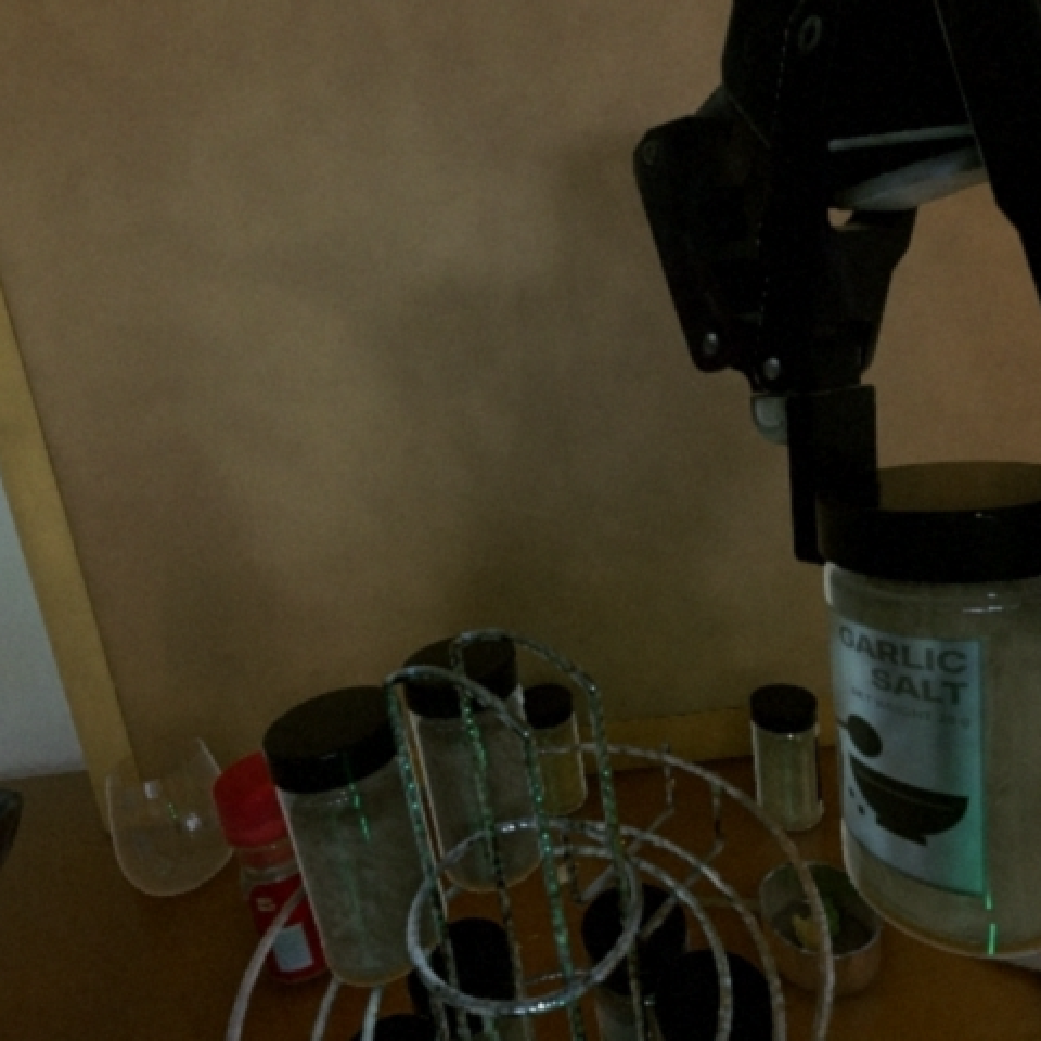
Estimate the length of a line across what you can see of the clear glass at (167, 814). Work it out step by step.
Actual size ≈ 11.0 cm
Endpoints: (157, 741), (178, 893)
Size in the image = √((178 - 157)² + (893 - 741)²) = 153 px
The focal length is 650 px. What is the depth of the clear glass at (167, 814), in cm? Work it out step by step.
Distance = focal length × actual size / size in the image = 650 × 11.0 / 153 = 46.7 cm
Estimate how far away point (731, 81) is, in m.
0.13
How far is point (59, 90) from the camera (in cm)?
45.4
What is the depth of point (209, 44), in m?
0.45
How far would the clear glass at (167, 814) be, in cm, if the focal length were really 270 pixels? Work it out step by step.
Distance = focal length × actual size / size in the image = 270 × 11.0 / 153 = 19.4 cm
